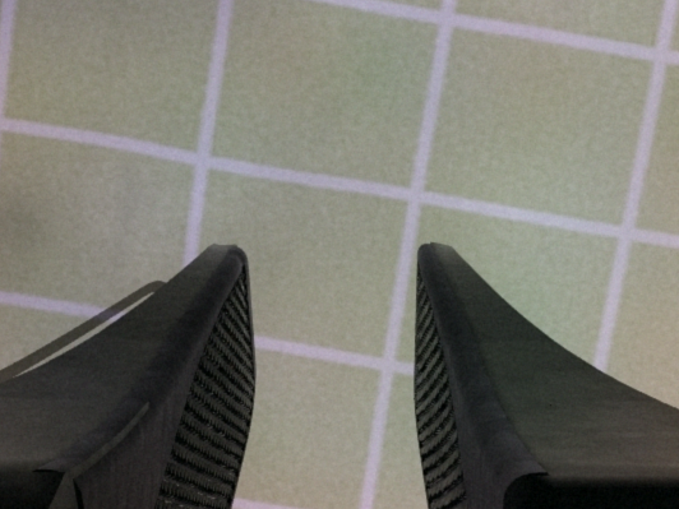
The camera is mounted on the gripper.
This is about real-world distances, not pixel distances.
The distance separating the spot at pixel (96, 356) and the spot at pixel (179, 426) is roughly 10 mm.
Comparing the spot at pixel (517, 477) with the spot at pixel (469, 267), the nearer to the camera is the spot at pixel (517, 477).
The depth of the spot at pixel (146, 456) is 68 mm.
